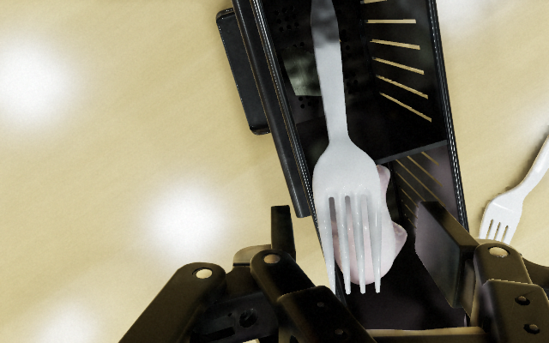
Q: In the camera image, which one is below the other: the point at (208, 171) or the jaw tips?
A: The jaw tips
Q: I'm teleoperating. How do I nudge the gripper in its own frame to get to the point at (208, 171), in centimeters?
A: 7.0 centimeters left, 2.1 centimeters down, 11.8 centimeters forward
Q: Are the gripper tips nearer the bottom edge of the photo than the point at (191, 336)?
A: No
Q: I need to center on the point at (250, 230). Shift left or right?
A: Left
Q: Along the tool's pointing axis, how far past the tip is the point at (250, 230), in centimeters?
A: 11.8 centimeters
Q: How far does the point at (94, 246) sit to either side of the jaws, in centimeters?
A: 15.1 centimeters left
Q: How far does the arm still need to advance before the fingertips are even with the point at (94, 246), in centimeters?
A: 11.8 centimeters
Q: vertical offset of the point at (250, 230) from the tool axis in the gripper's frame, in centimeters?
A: 6.3 centimeters down
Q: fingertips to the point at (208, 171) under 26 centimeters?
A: Yes
